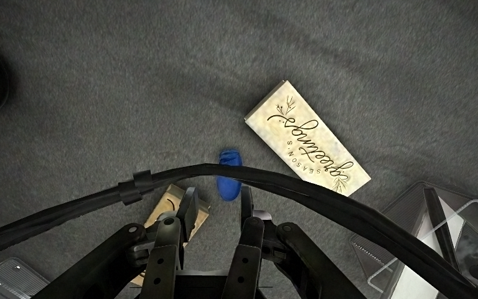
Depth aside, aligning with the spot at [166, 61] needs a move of 2.0 inches to the left and 4.1 inches up.
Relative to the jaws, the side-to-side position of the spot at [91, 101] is 5.0 inches to the left.
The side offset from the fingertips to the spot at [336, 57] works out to 4.2 inches to the right.
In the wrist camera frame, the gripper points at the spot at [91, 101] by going up.
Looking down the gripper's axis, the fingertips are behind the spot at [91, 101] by 2.4 inches.
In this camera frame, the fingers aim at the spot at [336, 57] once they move up.
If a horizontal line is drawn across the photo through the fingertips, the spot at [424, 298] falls below it.
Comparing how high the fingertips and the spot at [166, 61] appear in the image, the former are lower.
